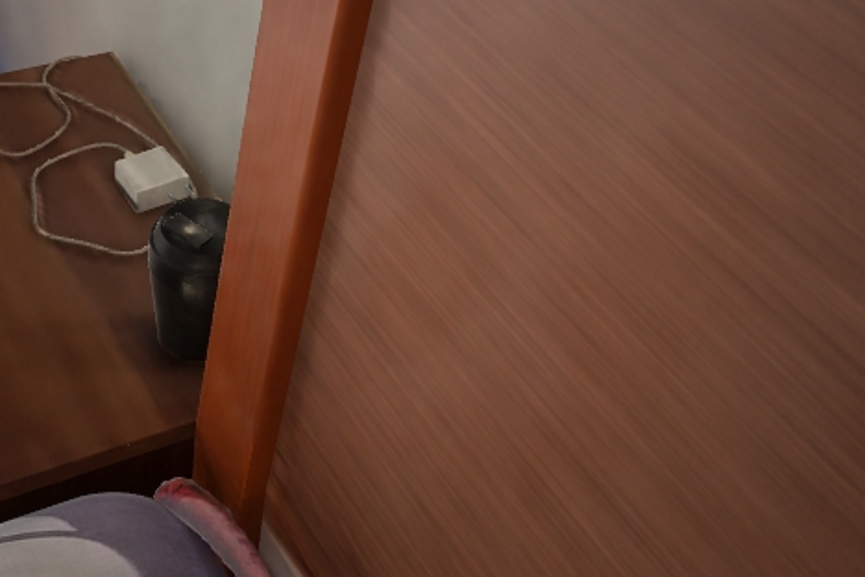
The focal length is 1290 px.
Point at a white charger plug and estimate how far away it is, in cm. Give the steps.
Location: (159, 176)
Edge pixels: (120, 190), (182, 169)
Span in the image = √((182 − 120)² + (190 − 169)²) = 65 px
True span ≈ 6.6 cm
Depth = focal length × true span / span in the image = 1290 × 6.6 / 65 = 131.0 cm
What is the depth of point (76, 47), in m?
1.614
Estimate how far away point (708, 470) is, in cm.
57.3
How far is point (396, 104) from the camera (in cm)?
73.6
